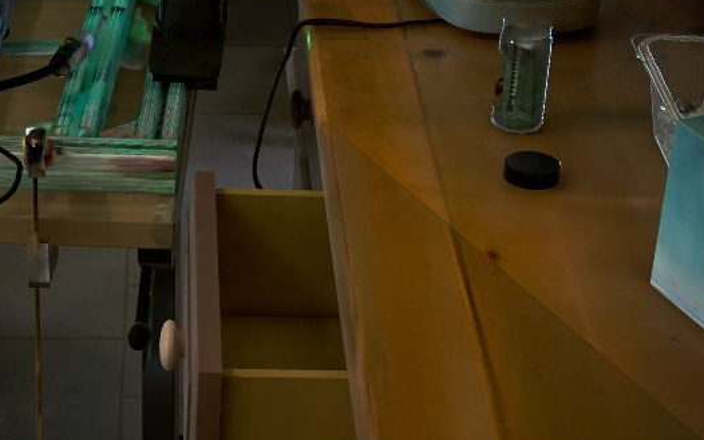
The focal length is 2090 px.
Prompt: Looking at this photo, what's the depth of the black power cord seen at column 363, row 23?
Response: 1.9m

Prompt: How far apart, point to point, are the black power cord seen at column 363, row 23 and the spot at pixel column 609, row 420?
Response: 0.7m

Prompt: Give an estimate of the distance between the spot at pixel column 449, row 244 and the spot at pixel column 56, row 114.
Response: 0.5m

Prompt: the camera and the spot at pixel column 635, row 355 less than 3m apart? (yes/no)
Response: Yes

